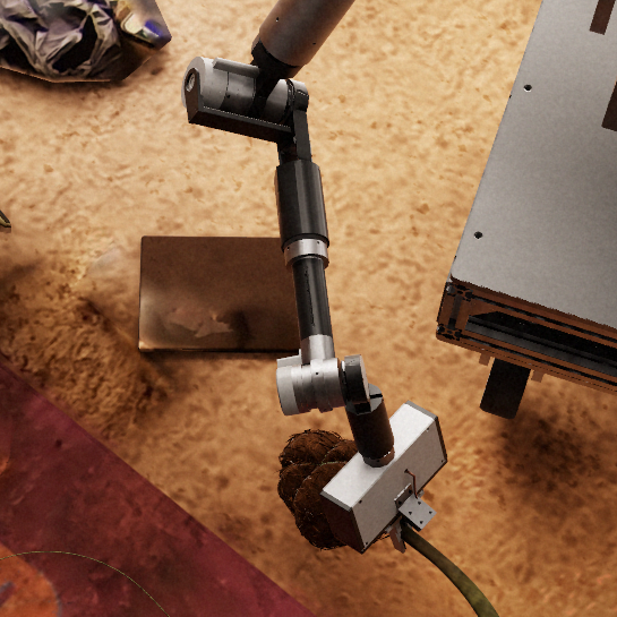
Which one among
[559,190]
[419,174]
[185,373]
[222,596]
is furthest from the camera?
[419,174]

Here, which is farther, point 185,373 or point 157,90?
point 157,90

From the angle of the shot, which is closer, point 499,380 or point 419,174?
point 499,380

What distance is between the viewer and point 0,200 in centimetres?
239.0

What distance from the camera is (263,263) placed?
92.67 inches

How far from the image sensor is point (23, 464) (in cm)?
220.7

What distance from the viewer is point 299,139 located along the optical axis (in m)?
2.007

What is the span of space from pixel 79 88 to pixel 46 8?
11.7 centimetres

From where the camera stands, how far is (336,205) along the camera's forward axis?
241.7cm

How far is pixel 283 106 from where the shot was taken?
2016 millimetres

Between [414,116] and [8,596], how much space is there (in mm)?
865

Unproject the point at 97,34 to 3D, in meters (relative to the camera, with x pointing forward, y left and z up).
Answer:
(2.466, 0.286, 0.373)

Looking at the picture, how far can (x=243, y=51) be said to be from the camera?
2.533 m

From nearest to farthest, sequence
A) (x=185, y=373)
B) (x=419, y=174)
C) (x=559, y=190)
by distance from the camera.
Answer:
1. (x=559, y=190)
2. (x=185, y=373)
3. (x=419, y=174)

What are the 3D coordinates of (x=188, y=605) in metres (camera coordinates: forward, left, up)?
(2.132, 0.141, -0.349)

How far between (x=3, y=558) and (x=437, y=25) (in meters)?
0.983

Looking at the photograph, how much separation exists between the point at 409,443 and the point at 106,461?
431mm

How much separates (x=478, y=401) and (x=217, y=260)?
38.2cm

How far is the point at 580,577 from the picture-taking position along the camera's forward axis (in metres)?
2.178

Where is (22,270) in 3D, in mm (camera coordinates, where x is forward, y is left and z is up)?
(2341, 370, 50)

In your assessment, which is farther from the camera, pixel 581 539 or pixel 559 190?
pixel 581 539

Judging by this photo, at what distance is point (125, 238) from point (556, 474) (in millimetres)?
635

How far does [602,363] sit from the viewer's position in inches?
79.09
